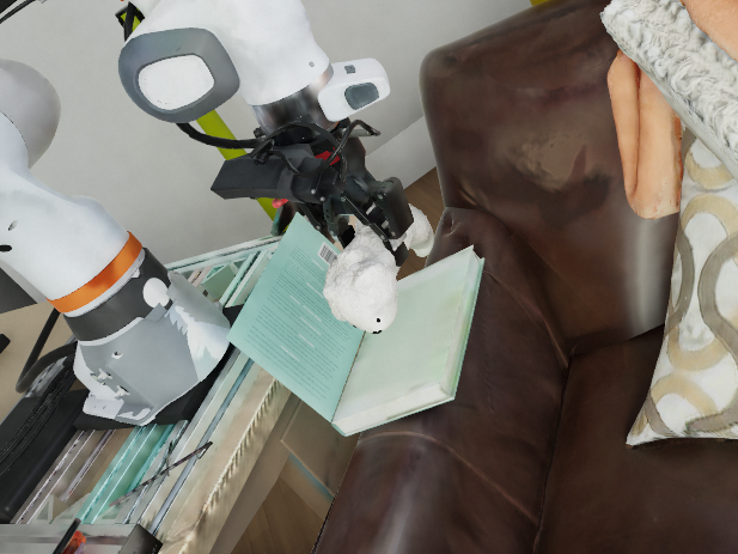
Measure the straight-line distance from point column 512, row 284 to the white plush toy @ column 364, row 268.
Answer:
Best guess: 32.1 centimetres.
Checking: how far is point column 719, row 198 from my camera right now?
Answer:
Depth: 74.8 centimetres.
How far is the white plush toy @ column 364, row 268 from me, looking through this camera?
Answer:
About 78.6 centimetres.
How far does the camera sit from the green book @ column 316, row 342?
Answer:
Somewhere near 92.9 centimetres.
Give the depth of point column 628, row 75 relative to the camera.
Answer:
It's about 82.3 centimetres away.
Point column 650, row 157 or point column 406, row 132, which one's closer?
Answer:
Point column 650, row 157, it seems.
